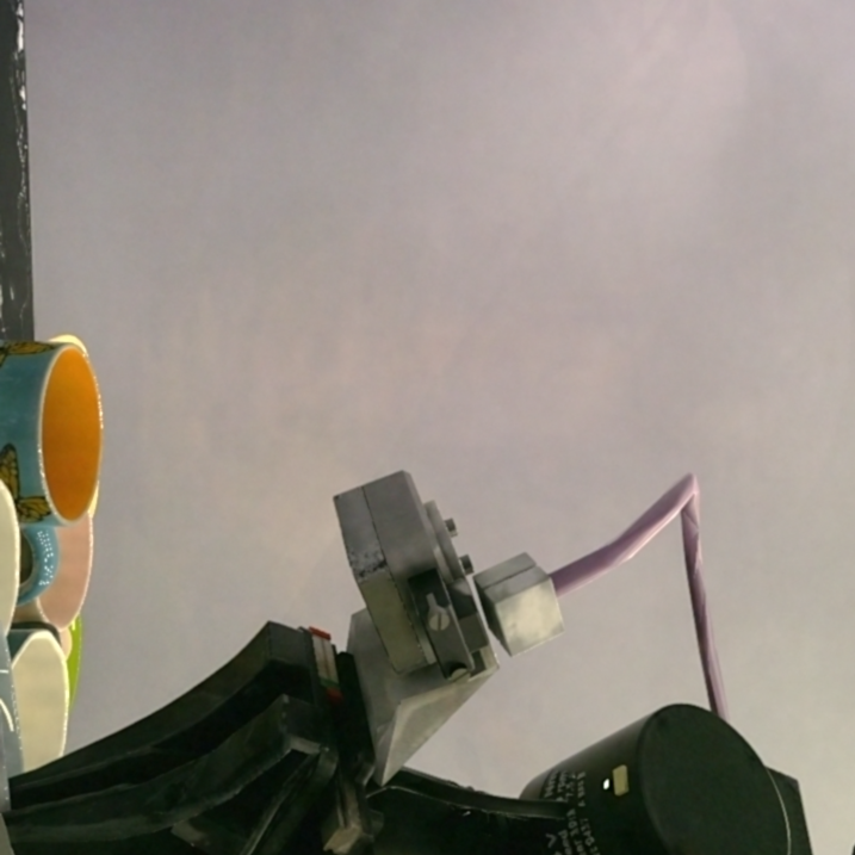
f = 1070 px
jaw tips to the spot at pixel x=454, y=829 forward along the tool axis (mm):
125
distance from fingertips to the spot at pixel x=59, y=800 (mm):
219
Euclidean distance to the spot at pixel x=689, y=582 from fingertips (mm):
334
